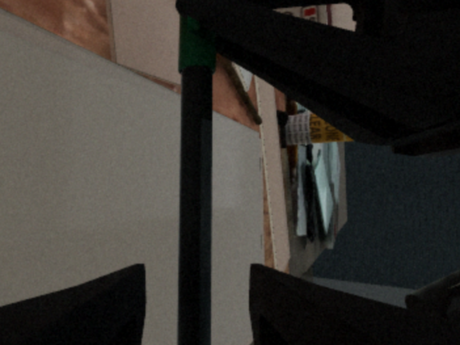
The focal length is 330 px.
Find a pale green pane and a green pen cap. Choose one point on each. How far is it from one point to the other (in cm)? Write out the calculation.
Pale green pane: pixel (324, 201), depth ~ 73.0 cm
Green pen cap: pixel (197, 38), depth ~ 10.0 cm
Offset across the image ~ 31.4 cm
Depth offset = 73.0 - 10.0 = 63.0 cm
Total distance = sqrt(offset across the image**2 + depth offset**2) = sqrt(31.4**2 + 63.0**2) = 70.4 cm
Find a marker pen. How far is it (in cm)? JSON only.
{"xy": [188, 278], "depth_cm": 9.5}
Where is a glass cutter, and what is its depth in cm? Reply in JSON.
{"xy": [248, 104], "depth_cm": 38.7}
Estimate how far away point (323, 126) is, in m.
0.501
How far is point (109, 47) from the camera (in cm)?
19.3
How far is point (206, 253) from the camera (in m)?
0.097
